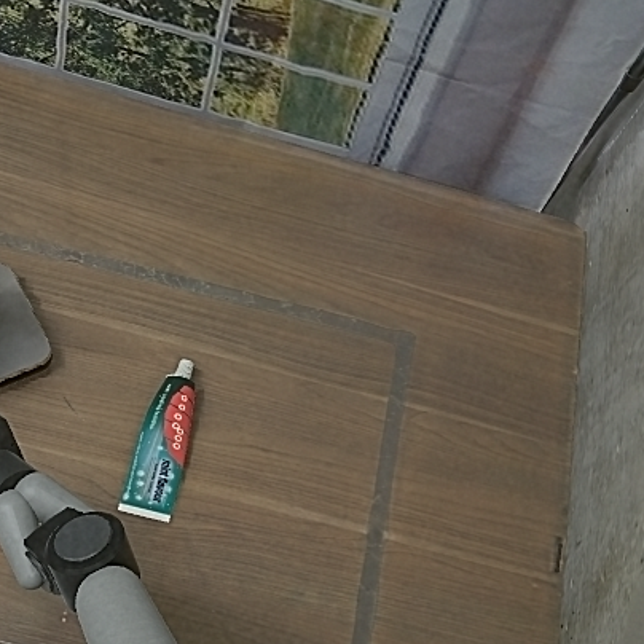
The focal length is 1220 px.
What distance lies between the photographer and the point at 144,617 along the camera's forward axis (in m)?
0.909

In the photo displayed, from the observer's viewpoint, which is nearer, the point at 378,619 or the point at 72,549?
the point at 72,549

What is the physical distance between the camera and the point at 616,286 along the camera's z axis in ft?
5.079

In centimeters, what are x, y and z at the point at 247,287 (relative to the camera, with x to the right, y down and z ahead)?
(-9.4, -4.4, 155.6)

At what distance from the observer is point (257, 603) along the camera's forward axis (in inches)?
53.75

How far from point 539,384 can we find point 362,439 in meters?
0.255

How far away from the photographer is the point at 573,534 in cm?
146.1

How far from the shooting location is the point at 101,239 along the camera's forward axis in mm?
1545

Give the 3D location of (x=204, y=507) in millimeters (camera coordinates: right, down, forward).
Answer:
(-133, 210, 1405)

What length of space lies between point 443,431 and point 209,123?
1.739 feet

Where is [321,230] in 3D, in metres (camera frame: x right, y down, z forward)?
(-0.001, -0.122, 1.622)

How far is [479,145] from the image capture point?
5.325 ft

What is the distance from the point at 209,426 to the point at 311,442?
12.3cm

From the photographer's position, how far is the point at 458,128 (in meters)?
1.605

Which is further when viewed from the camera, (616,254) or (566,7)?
(616,254)

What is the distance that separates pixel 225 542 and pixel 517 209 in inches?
25.24

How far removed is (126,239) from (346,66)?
0.356m

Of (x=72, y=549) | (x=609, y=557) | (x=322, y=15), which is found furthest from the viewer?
(x=322, y=15)

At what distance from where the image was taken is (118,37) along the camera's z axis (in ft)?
5.163

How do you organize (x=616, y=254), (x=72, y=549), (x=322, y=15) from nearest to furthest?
(x=72, y=549) → (x=322, y=15) → (x=616, y=254)

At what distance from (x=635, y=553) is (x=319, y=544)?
35.5 centimetres

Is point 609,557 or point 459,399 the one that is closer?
point 609,557

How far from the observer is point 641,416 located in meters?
1.354
